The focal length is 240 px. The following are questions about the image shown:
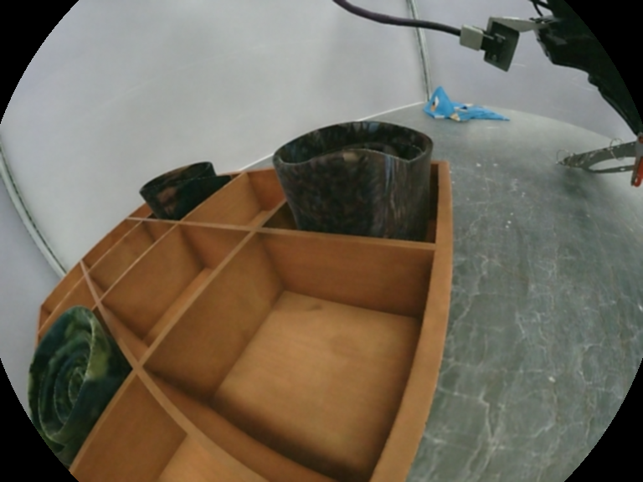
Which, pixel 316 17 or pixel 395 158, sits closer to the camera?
pixel 395 158

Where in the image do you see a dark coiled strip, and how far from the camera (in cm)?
(339, 168), 6.9 cm

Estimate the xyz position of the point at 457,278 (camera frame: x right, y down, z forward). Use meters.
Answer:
(0.079, 0.022, 0.120)

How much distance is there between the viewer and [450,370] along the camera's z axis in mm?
82

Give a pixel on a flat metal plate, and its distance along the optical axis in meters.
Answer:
(571,161), 0.163 meters

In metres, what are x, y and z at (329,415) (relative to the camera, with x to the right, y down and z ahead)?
(0.003, 0.069, 0.076)

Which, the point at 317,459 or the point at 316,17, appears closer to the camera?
the point at 317,459

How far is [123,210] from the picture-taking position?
1.046ft

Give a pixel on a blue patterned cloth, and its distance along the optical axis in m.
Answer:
(439, 100), 0.438 m

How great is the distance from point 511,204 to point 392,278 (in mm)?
157

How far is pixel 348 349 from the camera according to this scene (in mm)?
99

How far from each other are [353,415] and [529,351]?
8.7 cm

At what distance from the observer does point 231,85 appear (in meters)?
0.364

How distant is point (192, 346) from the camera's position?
8.1cm

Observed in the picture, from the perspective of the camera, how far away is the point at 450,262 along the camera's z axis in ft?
0.228

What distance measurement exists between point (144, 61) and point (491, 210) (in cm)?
53.5

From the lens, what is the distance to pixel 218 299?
0.094 m

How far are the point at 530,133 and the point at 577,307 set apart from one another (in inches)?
16.78

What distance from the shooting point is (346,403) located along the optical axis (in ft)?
0.258

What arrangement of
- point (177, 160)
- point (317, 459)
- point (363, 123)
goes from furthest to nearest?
point (177, 160), point (363, 123), point (317, 459)
